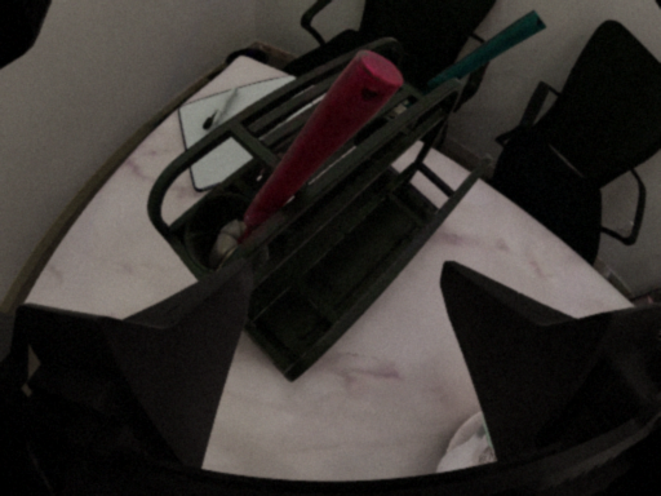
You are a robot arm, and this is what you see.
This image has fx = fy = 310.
**How far is the dark green dish rack located at <293, 297> from where the fingertips are?**
32 cm

**How far is the spot at <376, 443> from where the fingertips are?**
37 cm

**How far is the red handled utensil located at <364, 74> from where the fingertips are?**
8 cm

**How far is the teal handled utensil located at <475, 60> from where the fingertips are?**
30 cm

**How far is the spot at <488, 56> from where the fingertips are?**
30 cm

**How far is the spot at <403, 451> from where the fingertips are?**
39 cm

